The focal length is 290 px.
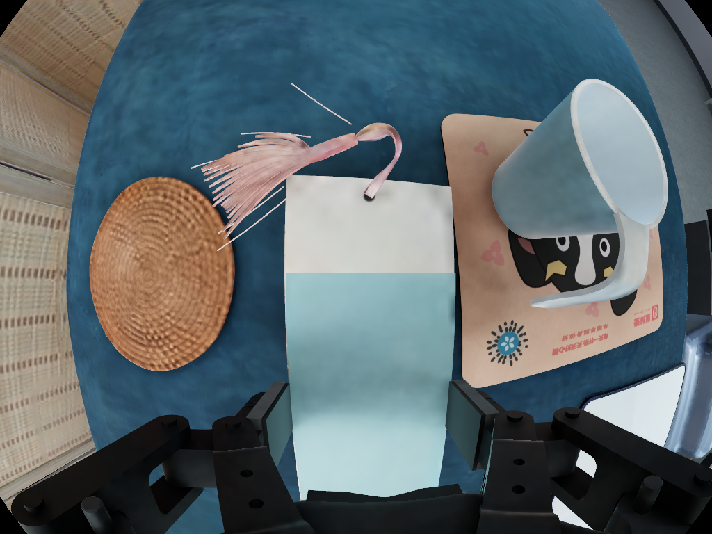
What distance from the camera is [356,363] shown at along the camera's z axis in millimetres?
110

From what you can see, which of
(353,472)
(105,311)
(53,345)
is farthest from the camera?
(53,345)

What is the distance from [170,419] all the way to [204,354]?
0.140 metres

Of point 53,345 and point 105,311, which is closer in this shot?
point 105,311

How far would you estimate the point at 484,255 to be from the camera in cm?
18.6

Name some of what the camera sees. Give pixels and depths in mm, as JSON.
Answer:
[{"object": "light blue cup", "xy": [617, 167], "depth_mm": 120}, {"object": "brown woven round coaster", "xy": [155, 237], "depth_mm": 183}]

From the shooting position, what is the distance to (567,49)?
0.198 meters

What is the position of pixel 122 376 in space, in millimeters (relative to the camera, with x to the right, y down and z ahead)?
(-205, 96, 185)

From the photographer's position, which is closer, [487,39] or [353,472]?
[353,472]

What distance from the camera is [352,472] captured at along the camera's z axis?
10.8 cm

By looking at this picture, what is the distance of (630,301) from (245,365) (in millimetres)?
333

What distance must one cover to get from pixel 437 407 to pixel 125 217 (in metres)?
0.254

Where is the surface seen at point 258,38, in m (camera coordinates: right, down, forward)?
(-0.088, -0.206, 0.196)

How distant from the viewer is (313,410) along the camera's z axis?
0.109m

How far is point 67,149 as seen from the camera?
0.826 ft

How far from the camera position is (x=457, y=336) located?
187 mm

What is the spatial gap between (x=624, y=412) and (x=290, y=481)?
0.323m

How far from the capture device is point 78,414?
29.0cm
